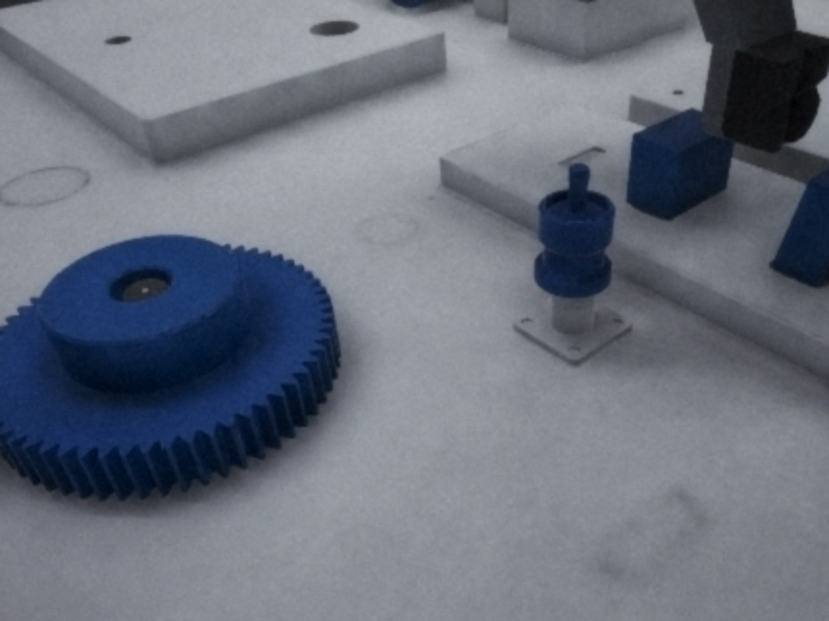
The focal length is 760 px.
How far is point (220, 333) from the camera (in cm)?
12.7
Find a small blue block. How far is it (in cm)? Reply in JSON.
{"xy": [824, 229], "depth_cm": 14.1}
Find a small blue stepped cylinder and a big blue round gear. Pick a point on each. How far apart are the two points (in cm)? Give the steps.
Small blue stepped cylinder: pixel (570, 268), depth ≈ 13.5 cm
Big blue round gear: pixel (75, 402), depth ≈ 12.4 cm
Gap in the image plane ≈ 8.5 cm
Depth gap = 13.5 - 12.4 = 1.1 cm
Straight-line distance = √(gap in the image plane² + depth gap²) = √(8.5² + 1.1²) = 8.6 cm
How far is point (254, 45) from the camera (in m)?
0.251
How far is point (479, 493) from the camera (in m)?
0.119
